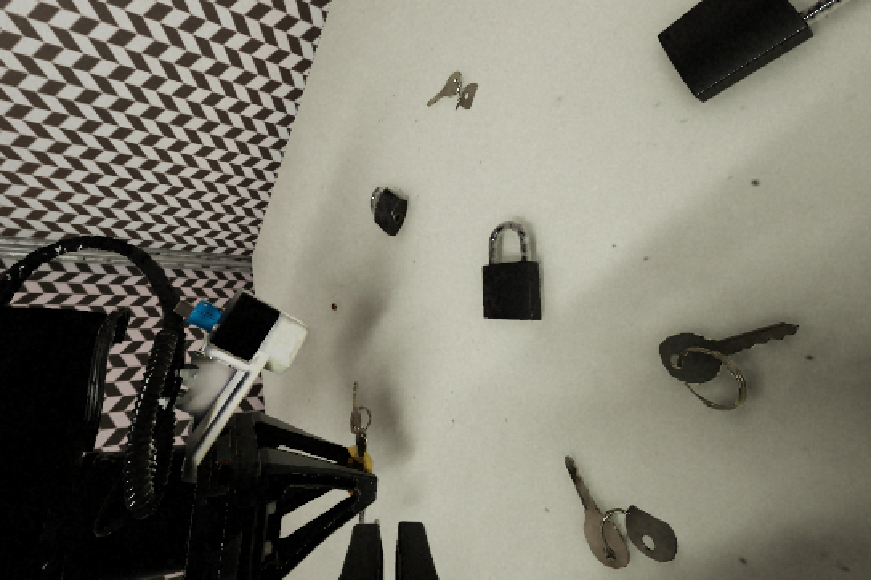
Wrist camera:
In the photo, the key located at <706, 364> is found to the right of the gripper.
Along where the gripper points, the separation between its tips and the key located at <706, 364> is 4.6 centimetres.
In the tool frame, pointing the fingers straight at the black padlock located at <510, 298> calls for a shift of 6.0 centimetres to the right and 2.0 centimetres up.
